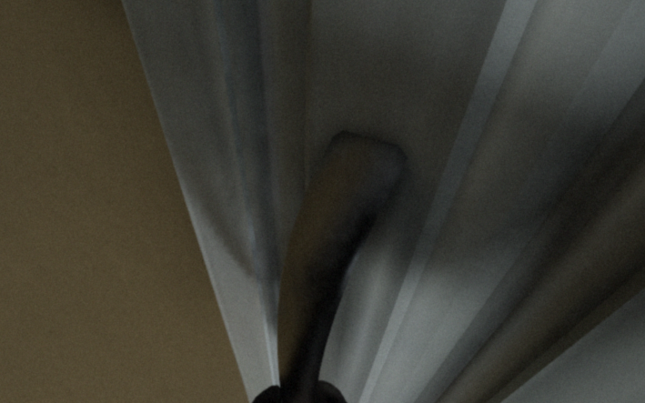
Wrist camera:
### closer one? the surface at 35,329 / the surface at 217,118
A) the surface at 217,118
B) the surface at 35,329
A) the surface at 217,118

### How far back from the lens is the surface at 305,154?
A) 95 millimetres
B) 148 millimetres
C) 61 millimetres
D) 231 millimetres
C) 61 millimetres

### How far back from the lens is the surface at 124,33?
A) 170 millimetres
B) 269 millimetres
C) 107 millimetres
B) 269 millimetres

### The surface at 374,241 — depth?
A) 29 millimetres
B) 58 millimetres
B) 58 millimetres

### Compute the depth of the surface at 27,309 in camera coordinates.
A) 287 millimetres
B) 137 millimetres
A) 287 millimetres

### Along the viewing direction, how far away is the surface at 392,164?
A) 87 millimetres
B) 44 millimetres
B) 44 millimetres

